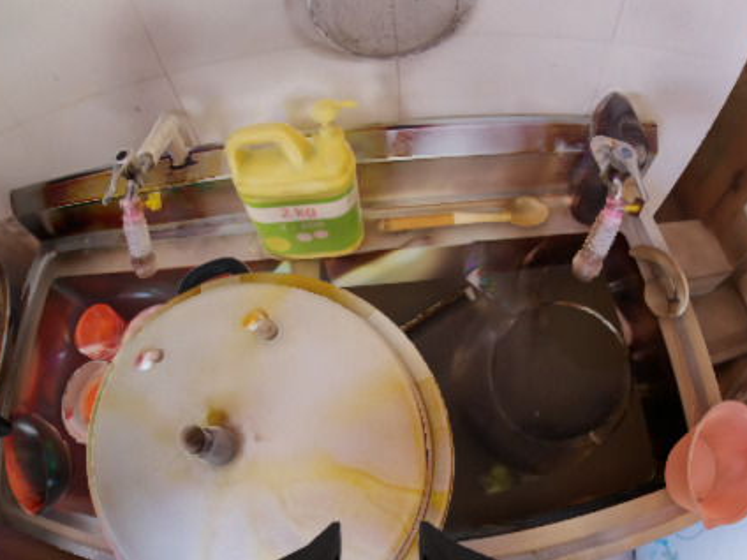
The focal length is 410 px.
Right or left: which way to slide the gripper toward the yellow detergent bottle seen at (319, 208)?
left
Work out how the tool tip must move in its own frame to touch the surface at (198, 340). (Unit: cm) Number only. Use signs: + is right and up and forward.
[-13.9, +4.5, +16.1]
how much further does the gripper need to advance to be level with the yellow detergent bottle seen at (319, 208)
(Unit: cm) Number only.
35.9
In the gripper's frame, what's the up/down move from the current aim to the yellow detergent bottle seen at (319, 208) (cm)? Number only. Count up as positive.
+17.5
